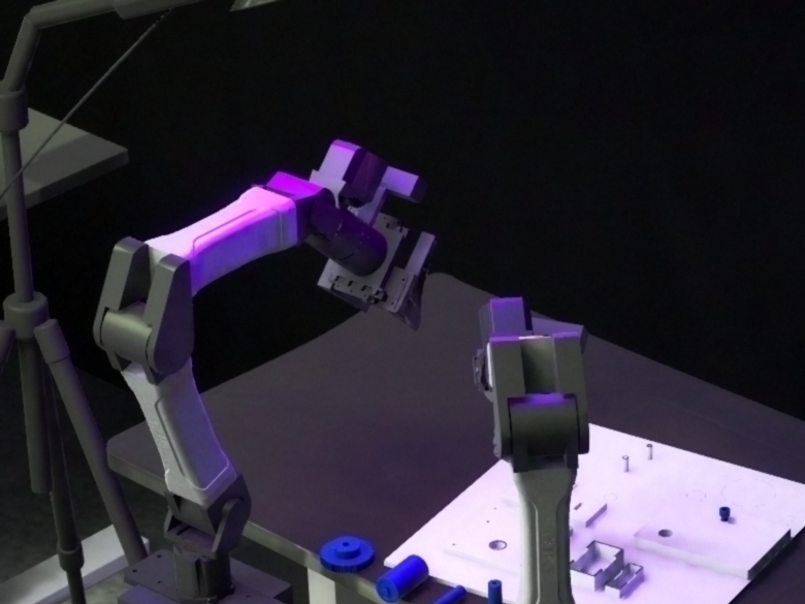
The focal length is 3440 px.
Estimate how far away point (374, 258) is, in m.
3.895
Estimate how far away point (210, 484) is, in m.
3.789
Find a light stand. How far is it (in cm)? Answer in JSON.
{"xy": [46, 472], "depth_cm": 428.1}
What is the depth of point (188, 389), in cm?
371.4
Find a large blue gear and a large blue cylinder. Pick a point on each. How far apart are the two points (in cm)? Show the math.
Large blue gear: at (352, 559), depth ≈ 392.3 cm
Large blue cylinder: at (392, 593), depth ≈ 385.2 cm
Offset in the image plane ≈ 6.1 cm
Depth offset = 392.3 - 385.2 = 7.1 cm
Total distance = sqrt(offset in the image plane^2 + depth offset^2) = sqrt(6.1^2 + 7.1^2) = 9.4 cm
